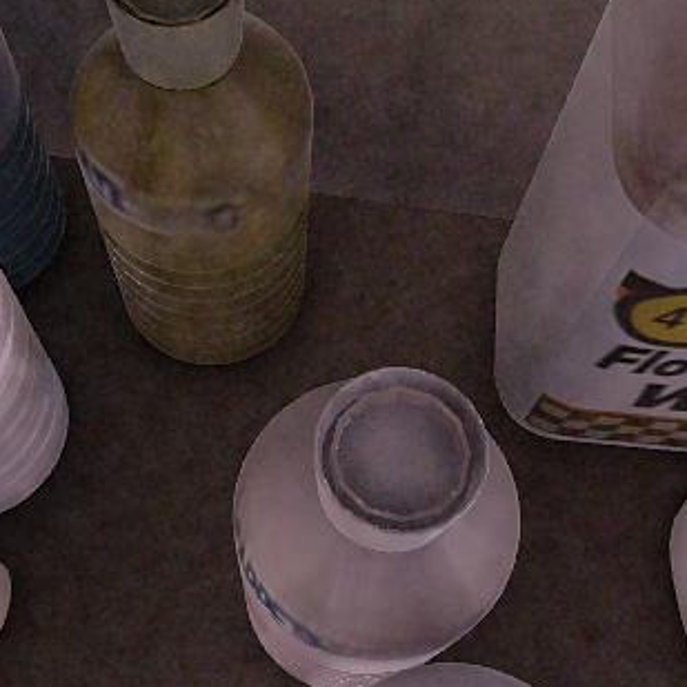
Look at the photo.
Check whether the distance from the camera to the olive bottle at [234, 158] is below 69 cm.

Yes.

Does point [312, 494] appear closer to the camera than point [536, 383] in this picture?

Yes.

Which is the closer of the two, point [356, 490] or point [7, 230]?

Point [356, 490].

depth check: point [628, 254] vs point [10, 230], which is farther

Point [10, 230].

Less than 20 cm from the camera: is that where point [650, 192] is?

No.

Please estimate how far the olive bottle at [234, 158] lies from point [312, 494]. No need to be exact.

12 cm.

